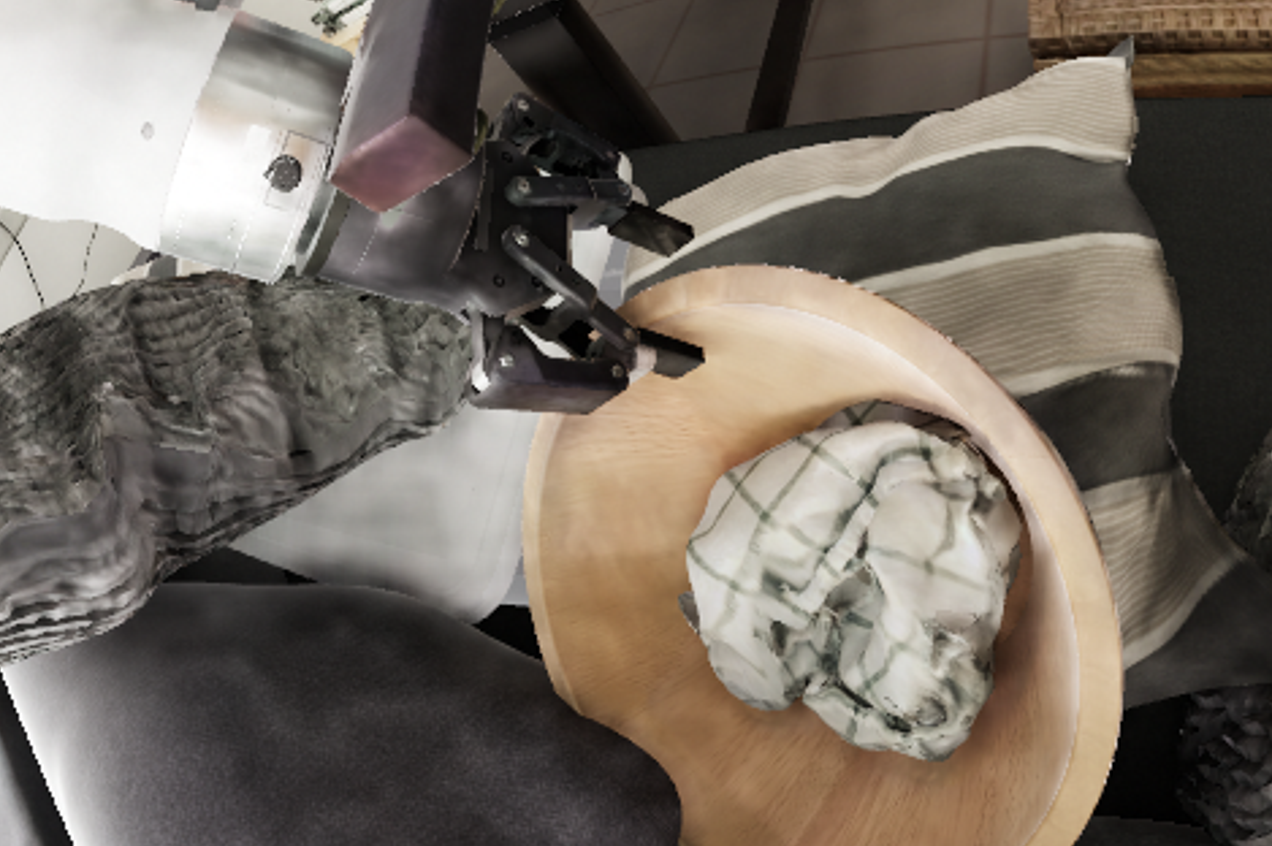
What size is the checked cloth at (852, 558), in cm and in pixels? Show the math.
Real span ≈ 16.2 cm
Opposite edges: (819, 718), (885, 401)
Apparent span = sqrt((885 - 819)^2 + (718 - 401)^2) = 324 px
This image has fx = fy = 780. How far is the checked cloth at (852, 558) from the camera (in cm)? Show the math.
Distance = focal length * real span / apparent span = 780 * 16.2 / 324 = 39.0 cm
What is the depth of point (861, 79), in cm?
144.9
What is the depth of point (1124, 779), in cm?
38.1
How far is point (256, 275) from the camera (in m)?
0.228
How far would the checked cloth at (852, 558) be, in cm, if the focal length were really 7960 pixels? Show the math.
Distance = focal length * real span / apparent span = 7960 * 16.2 / 324 = 398.0 cm
